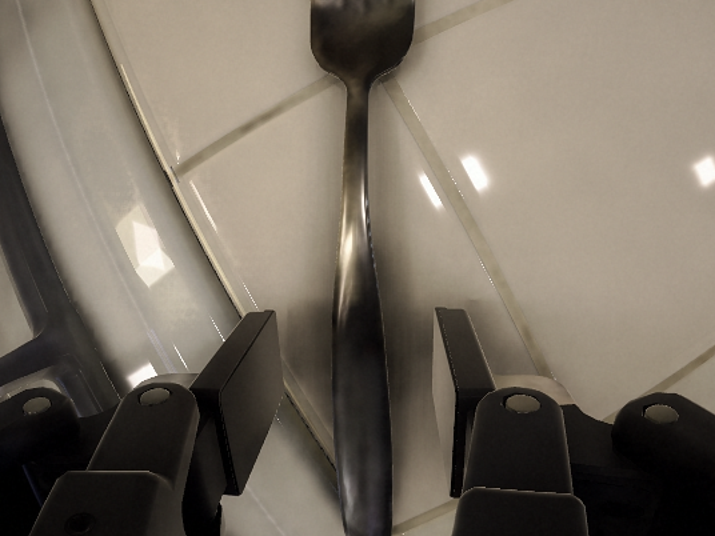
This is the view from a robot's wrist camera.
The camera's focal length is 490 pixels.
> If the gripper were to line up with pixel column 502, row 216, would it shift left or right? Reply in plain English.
Relative to my fingers, pixel column 502, row 216 is on my right.
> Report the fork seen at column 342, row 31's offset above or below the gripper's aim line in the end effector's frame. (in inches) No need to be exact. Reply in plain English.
For the arm to point straight at the fork seen at column 342, row 31, its up/down shift in the gripper's own frame is 3 in up.
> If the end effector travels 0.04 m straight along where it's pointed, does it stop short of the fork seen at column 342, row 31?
No
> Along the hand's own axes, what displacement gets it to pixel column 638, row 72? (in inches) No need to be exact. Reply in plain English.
In the end effector's own frame, reaching pixel column 638, row 72 takes a move of 3 in right, 3 in up and 1 in forward.
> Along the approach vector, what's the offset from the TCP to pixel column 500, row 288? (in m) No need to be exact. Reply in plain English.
Depth-wise, along the approach, pixel column 500, row 288 lies in front of the fingers by 0.01 m.
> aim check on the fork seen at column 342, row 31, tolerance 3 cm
No
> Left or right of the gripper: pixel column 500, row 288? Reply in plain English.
Measured against the claw, pixel column 500, row 288 lies right.
